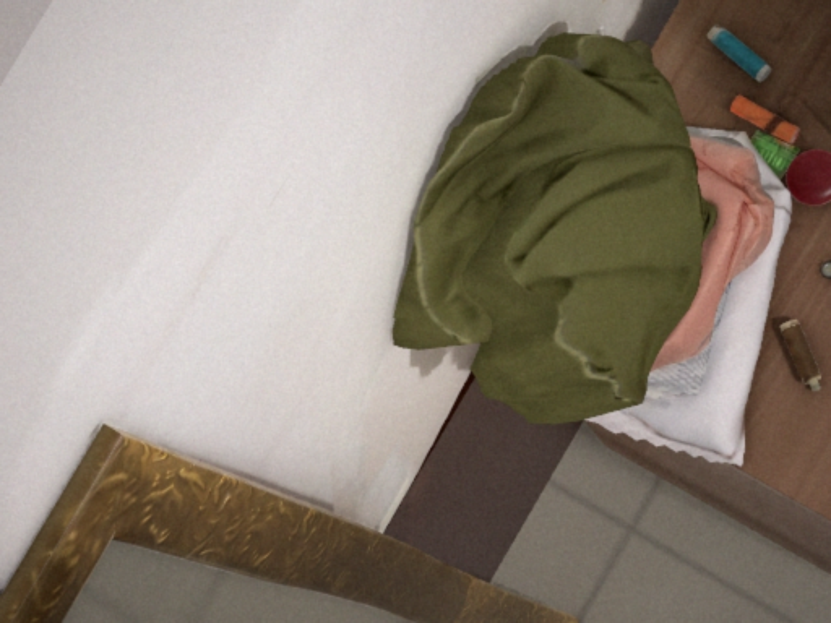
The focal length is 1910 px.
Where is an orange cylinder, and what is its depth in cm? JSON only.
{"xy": [750, 114], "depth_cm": 157.9}
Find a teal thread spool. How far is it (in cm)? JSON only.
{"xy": [745, 60], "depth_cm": 158.8}
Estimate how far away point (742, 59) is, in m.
1.59
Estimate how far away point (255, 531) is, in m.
1.30
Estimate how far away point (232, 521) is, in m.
1.26
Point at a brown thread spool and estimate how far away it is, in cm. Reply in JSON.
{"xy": [799, 349], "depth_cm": 153.5}
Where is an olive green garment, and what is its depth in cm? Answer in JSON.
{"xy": [552, 211], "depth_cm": 137.8}
